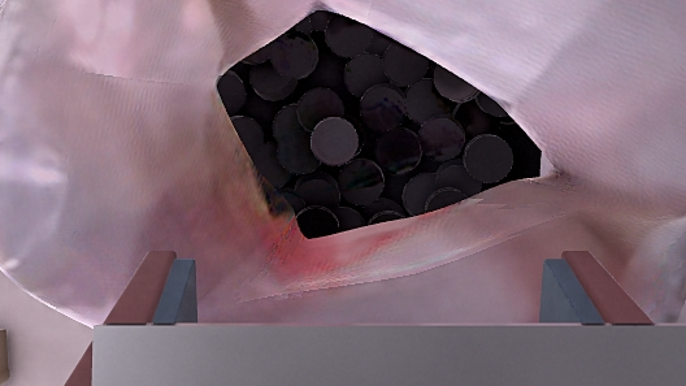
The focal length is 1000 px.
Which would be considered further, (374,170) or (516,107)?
(374,170)

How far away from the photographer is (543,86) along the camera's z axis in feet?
1.51

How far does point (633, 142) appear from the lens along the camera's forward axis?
17.33 inches

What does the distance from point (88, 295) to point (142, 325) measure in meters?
0.45

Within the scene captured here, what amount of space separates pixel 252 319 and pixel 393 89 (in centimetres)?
24.6

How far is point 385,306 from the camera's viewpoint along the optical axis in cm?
48.9

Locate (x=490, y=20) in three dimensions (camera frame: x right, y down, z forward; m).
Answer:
(0.065, -0.076, 0.442)

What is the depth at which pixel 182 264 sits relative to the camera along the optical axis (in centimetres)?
14.7

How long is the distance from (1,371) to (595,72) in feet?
2.01

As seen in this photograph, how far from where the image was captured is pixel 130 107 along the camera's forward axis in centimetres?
45.1

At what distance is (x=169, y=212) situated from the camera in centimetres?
48.6

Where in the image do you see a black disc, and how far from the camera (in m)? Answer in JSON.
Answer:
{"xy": [483, 160], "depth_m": 0.693}

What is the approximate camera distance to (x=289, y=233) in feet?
1.81

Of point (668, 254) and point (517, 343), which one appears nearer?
point (517, 343)

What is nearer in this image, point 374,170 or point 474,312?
point 474,312

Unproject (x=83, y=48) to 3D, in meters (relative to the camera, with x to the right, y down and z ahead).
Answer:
(-0.108, -0.060, 0.414)

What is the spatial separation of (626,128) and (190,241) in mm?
215

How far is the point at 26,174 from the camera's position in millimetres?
414
